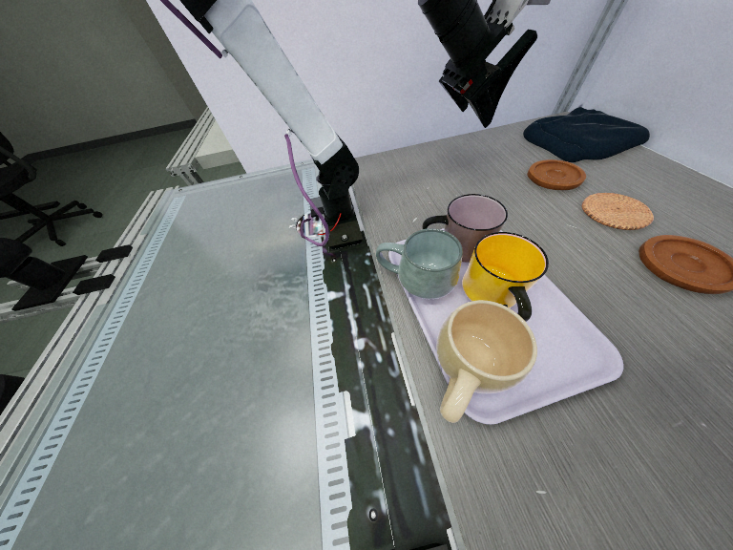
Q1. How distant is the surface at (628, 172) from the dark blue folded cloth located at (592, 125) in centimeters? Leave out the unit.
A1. 17.0

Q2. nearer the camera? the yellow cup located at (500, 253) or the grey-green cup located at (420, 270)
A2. grey-green cup

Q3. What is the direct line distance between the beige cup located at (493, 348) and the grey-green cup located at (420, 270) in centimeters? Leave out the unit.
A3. 14.3

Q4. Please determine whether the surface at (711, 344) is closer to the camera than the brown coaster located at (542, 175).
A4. yes

